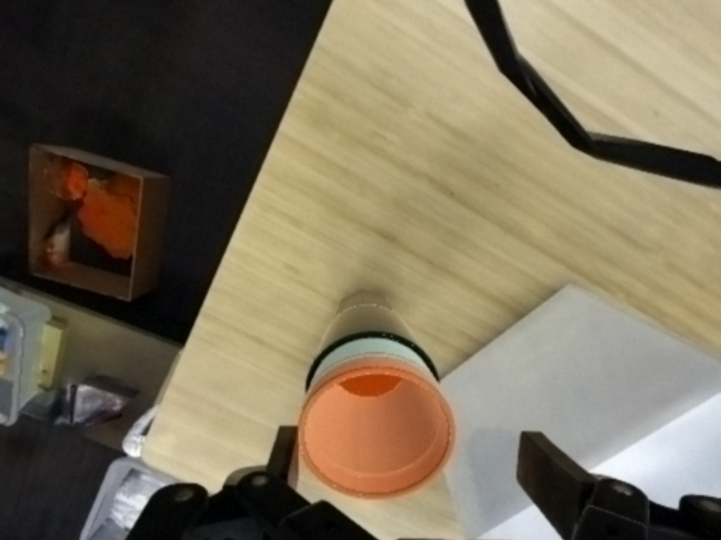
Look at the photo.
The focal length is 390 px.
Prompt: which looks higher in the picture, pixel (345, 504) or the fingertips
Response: The fingertips

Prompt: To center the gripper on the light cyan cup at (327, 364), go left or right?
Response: Left

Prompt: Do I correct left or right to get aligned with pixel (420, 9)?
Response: Right

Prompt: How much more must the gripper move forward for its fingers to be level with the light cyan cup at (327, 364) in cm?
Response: 3.7 cm

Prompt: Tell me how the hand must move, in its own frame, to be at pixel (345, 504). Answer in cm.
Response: Left: 1.7 cm, then down: 18.7 cm, then forward: 23.2 cm

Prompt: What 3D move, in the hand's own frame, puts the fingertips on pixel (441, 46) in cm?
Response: Right: 4.6 cm, then up: 22.3 cm, then forward: 14.4 cm

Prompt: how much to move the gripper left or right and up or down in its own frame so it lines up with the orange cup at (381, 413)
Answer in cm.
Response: Right: 0.2 cm, then down: 2.4 cm

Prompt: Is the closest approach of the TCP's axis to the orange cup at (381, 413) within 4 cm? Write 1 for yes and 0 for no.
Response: 1

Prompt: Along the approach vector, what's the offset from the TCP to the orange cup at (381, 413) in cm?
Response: 8.6 cm

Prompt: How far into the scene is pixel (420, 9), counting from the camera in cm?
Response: 26.6 cm

